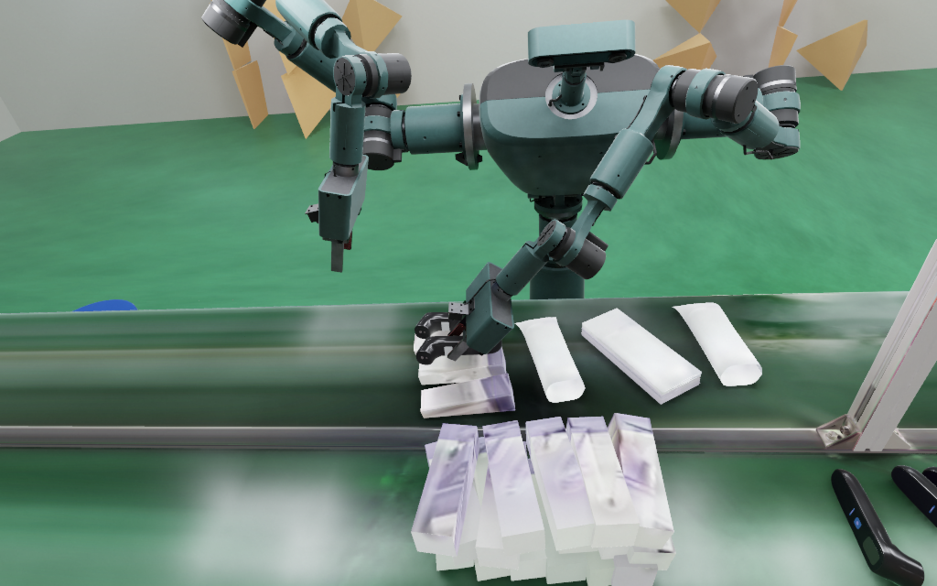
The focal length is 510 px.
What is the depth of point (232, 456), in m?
0.870
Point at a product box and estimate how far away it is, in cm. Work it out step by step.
Position in the image: (522, 492)
Edge pixels: (503, 423), (526, 552)
Size in pixels = sqrt((526 - 503)^2 + (552 - 423)^2) = 131 px
Actual size ≈ 16.3 cm
Depth = focal length * actual size / size in pixels = 510 * 16.3 / 131 = 63.5 cm
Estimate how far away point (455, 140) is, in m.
1.009
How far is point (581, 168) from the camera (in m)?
1.027
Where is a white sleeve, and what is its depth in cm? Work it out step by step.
Position in the image: (716, 346)
Edge pixels: (695, 304), (747, 384)
Size in pixels = sqrt((747 - 695)^2 + (384 - 304)^2) = 95 px
Actual size ≈ 18.1 cm
Depth = focal length * actual size / size in pixels = 510 * 18.1 / 95 = 97.2 cm
